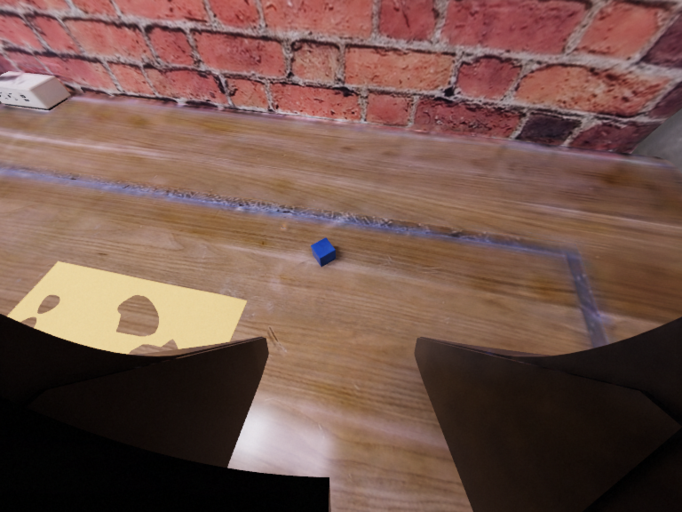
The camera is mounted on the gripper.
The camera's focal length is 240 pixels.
quick check: the pale yellow sheet at (83, 325) or the white box at (32, 96) closer to cam?
[A] the pale yellow sheet [B] the white box
A
How much farther from the camera is pixel (147, 112) than the blue block at (326, 251)?
[A] 9 inches [B] 3 inches [C] 6 inches
A
Estimate the distance between the camera and pixel (413, 237).
[A] 24 inches [B] 15 inches
B
